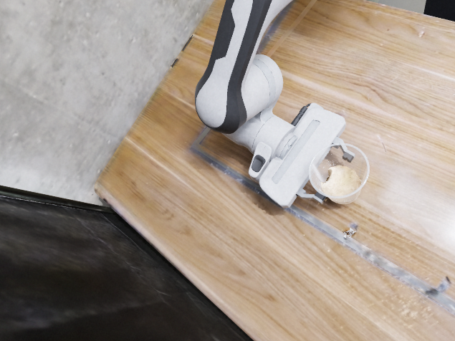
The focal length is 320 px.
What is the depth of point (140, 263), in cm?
72.2
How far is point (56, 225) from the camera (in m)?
0.666
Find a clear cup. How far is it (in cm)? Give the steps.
Position in the image: (317, 165)
Endpoints: (324, 196), (353, 145)
Span in the image = √((353 - 324)² + (196 - 145)²) = 59 px
Actual span ≈ 9.5 cm
Distance = focal length · actual span / span in the image = 320 · 9.5 / 59 = 51.5 cm
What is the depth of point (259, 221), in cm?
68.1
